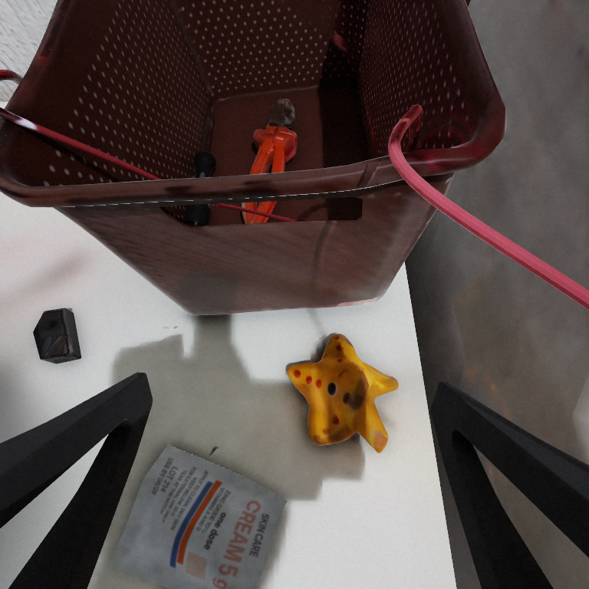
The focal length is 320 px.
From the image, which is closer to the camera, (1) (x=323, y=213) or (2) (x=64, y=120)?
(2) (x=64, y=120)

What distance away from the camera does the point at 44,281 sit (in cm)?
25.2

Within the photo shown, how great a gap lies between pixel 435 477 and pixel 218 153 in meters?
0.318

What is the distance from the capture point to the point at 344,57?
31.4 cm

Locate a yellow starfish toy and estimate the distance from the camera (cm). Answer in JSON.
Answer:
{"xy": [330, 386], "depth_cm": 19.2}

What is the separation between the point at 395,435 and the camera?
20.4cm

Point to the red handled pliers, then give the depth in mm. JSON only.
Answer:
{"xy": [284, 145], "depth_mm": 273}

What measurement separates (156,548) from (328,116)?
1.195 feet

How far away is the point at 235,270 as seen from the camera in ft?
0.555

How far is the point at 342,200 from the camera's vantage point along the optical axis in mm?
269

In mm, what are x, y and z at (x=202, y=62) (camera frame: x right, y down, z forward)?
(-90, -225, 308)

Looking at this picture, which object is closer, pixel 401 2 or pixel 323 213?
pixel 401 2

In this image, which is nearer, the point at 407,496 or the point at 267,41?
the point at 407,496

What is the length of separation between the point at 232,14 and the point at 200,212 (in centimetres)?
18.4

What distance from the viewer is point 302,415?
0.684 ft

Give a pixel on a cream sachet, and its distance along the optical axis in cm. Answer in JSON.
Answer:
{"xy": [185, 529], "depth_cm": 17.4}

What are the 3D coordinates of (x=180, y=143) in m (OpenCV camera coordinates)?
(-0.094, -0.126, 0.263)

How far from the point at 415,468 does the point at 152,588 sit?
0.523 ft

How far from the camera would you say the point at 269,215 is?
7.99 inches

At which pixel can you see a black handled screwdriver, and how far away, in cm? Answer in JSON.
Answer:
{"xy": [204, 170], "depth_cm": 27.6}

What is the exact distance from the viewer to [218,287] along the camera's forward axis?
7.43 inches

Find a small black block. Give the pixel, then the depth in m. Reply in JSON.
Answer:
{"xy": [48, 331], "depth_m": 0.221}
